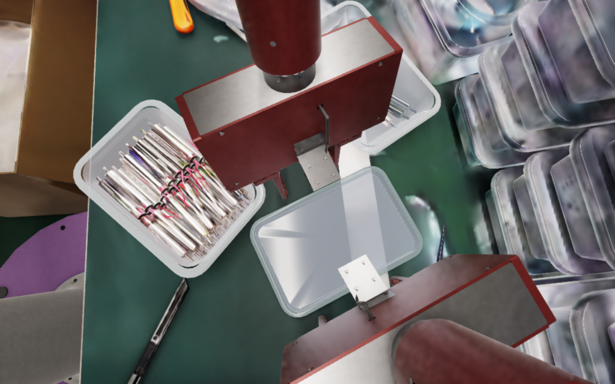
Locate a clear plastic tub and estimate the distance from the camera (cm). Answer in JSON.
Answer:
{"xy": [544, 230], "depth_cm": 28.1}

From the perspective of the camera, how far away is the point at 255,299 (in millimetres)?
359

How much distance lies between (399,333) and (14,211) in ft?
4.270

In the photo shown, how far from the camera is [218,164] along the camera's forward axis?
239mm

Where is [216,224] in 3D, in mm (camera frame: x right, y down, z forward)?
(-96, 34, 338)

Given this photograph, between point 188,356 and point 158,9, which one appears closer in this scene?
point 188,356

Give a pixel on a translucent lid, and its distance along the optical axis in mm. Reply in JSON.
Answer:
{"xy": [347, 218], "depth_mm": 381}

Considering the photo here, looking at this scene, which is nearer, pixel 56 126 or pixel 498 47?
pixel 498 47

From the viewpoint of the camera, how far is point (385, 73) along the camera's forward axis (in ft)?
0.794

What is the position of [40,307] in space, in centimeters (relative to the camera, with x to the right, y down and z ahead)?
(-44.8, 19.4, 53.7)

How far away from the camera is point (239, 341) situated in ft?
1.144

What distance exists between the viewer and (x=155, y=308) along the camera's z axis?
35.4 cm

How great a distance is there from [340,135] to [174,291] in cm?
25.2

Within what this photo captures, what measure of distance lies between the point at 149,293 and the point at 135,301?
17mm

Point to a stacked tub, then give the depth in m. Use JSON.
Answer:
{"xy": [546, 93], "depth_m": 0.249}

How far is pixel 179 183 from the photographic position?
356mm

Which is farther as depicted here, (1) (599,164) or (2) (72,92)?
(2) (72,92)

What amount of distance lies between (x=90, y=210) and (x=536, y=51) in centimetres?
47.7

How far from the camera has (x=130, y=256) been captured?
0.367 m

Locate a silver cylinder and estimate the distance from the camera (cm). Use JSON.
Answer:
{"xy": [119, 180], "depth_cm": 34.0}

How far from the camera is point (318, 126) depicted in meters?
0.259
